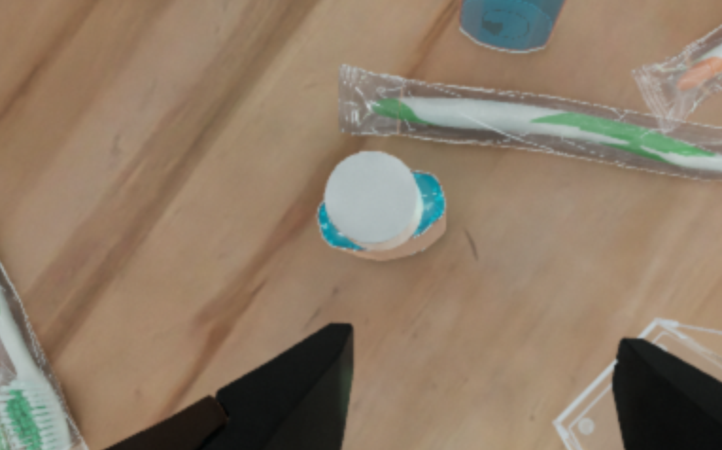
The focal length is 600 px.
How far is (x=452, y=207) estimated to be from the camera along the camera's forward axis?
8.99 inches

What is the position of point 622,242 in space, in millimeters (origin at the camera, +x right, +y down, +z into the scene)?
(99, 7, 218)

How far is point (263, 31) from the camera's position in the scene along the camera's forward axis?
0.802 feet

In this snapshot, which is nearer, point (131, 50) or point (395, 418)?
point (395, 418)

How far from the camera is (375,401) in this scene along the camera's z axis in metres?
0.225

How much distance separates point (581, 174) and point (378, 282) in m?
0.087

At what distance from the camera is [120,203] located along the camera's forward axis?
24.6 cm

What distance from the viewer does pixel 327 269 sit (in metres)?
0.232

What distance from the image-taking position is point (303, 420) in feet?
0.248

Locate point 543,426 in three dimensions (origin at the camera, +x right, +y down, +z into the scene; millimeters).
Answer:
(68, 76, 216)

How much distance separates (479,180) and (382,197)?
0.313 feet

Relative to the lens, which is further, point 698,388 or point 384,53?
point 384,53

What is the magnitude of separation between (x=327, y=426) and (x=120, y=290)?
0.177 m

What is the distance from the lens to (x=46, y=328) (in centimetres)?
24.5

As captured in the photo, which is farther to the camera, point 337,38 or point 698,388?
point 337,38

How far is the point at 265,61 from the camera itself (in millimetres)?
243

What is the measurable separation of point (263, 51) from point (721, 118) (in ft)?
0.583
